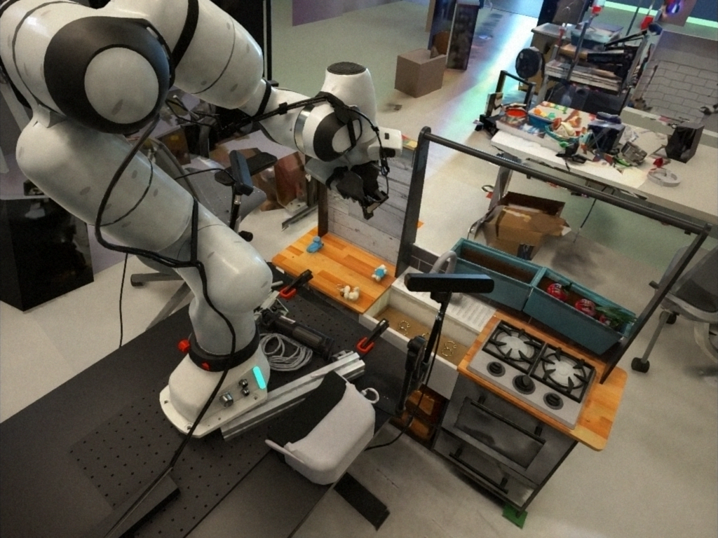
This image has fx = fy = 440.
When the coiled grey cable at [291, 367] and the white headset at [346, 417] are compared by distance to the camera, the closer is the white headset.
The camera sees the oven drawer at [475, 468] at a depth of 1.5 m.
Seen from the camera, of the oven door at [498, 438] and the spot at pixel [460, 212] the further one is the spot at pixel [460, 212].
The straight-line distance between the oven door at [498, 438] and the enabling switch at [314, 340] is 0.7 m.
In this image, the depth of the enabling switch at [314, 340] is roughly 1.0 m.
The spot at pixel [256, 449] is at a depth of 0.9 m.
